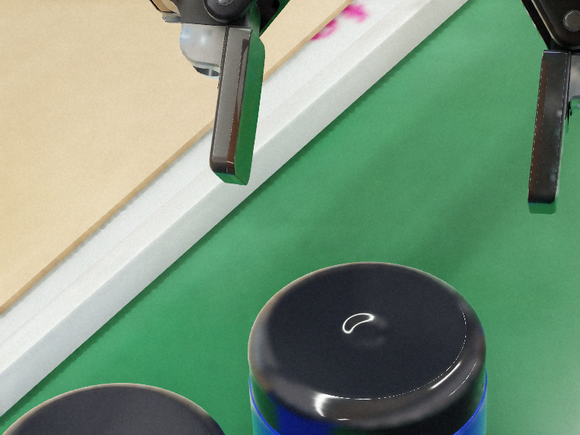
| far object the spot at pixel 389,371 vs the spot at pixel 69,10 | the spot at pixel 69,10 |
| the spot at pixel 69,10 → the spot at pixel 87,83 length | 2 in |
| the spot at pixel 9,316 depth (from camera) | 19 in |
